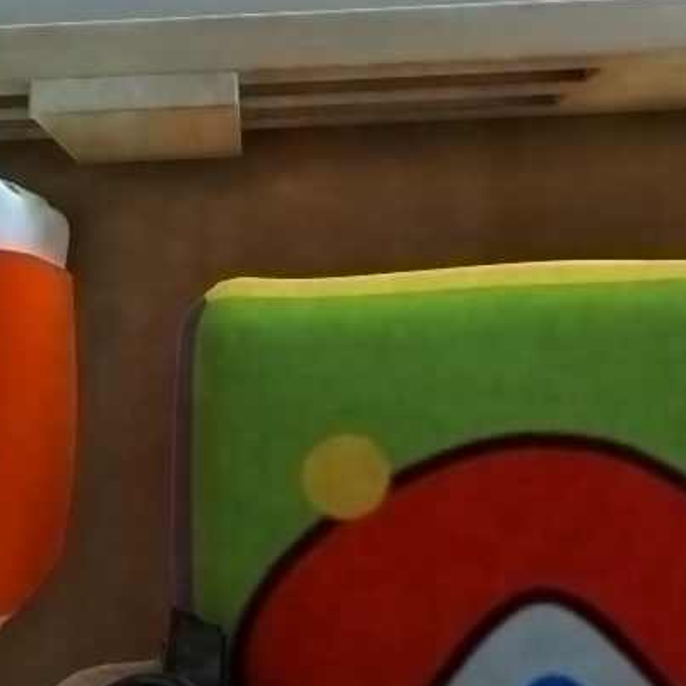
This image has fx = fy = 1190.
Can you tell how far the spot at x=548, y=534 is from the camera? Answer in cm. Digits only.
13.4
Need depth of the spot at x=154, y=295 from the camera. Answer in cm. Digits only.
22.2
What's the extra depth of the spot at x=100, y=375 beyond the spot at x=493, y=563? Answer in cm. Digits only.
8.8
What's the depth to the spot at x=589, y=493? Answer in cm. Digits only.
13.4
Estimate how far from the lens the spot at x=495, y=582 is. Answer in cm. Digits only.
13.3
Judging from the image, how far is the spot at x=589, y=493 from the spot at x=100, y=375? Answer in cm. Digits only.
11.3
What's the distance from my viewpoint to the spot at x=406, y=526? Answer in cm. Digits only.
13.3
